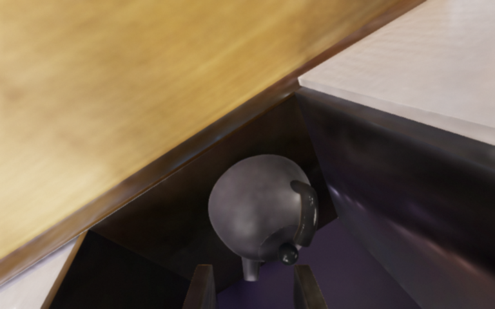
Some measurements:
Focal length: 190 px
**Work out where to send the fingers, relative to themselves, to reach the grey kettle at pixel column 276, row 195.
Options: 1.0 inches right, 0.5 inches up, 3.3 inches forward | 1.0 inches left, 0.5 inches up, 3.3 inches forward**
1.0 inches right, 0.5 inches up, 3.3 inches forward

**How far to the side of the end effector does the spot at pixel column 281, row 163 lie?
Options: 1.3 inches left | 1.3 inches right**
1.3 inches right

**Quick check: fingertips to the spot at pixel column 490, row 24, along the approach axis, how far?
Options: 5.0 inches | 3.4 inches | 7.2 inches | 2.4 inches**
2.4 inches

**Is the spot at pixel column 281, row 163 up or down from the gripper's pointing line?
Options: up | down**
up

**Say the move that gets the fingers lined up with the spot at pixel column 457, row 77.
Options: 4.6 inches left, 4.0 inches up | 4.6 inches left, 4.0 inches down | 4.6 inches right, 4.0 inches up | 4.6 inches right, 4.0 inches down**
4.6 inches right, 4.0 inches up

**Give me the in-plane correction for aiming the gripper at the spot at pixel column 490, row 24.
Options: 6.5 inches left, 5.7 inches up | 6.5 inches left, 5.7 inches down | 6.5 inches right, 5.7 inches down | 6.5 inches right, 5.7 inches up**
6.5 inches right, 5.7 inches up

